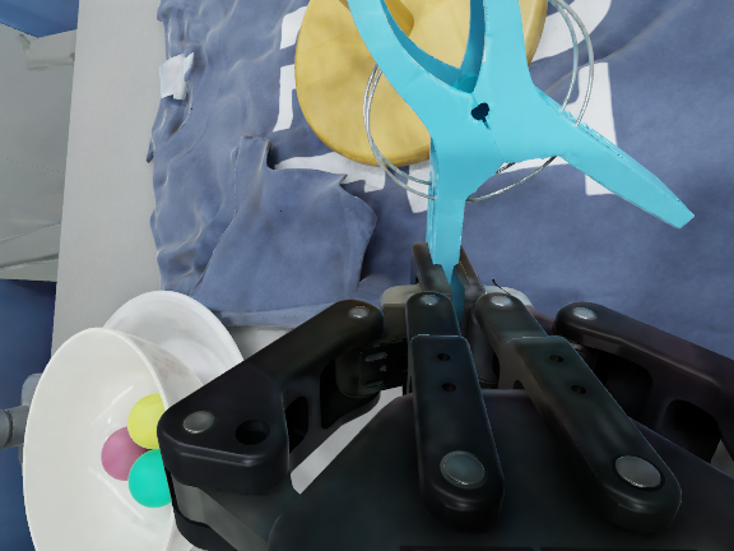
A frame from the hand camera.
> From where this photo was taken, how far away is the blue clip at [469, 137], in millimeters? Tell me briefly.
127 mm, roughly.
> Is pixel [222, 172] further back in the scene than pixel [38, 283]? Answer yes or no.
no
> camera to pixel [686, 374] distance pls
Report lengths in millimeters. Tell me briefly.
Approximately 107 mm.
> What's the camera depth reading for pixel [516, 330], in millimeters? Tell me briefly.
Looks like 116 mm.
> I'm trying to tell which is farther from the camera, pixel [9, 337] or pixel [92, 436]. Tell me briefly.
That would be pixel [9, 337].
